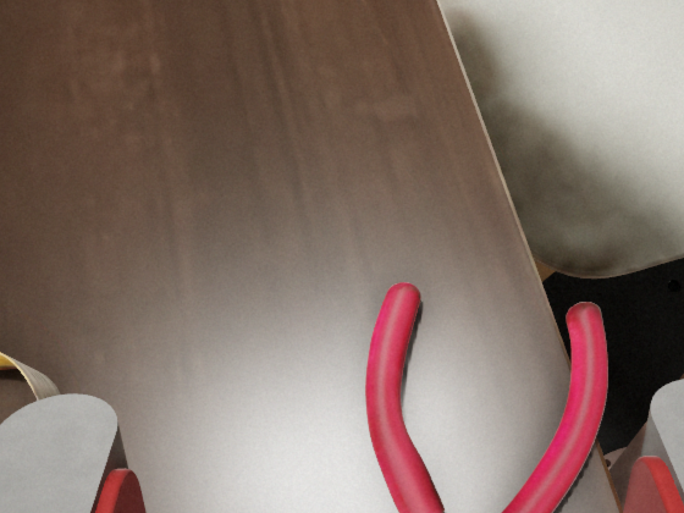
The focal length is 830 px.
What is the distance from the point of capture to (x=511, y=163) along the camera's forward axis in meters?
0.62

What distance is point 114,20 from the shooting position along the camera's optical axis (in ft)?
0.99

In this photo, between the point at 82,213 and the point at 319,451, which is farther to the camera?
the point at 82,213

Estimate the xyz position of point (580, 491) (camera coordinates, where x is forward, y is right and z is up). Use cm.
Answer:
(21.1, 6.0, -6.0)

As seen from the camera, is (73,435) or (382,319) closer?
(73,435)

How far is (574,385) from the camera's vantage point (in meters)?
0.21

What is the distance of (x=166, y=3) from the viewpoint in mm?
303

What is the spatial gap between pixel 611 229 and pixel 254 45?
37.5 cm

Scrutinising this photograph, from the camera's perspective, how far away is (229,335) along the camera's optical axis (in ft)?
0.79

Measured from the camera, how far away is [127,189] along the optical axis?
0.27 metres

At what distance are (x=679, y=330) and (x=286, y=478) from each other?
625 mm

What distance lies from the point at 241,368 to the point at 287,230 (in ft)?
0.15

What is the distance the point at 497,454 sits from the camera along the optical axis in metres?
0.22

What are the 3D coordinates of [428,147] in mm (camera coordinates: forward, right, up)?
(262, 27, 35)

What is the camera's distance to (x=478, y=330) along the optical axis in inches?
9.18

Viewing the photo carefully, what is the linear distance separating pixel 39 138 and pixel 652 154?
1.528 ft
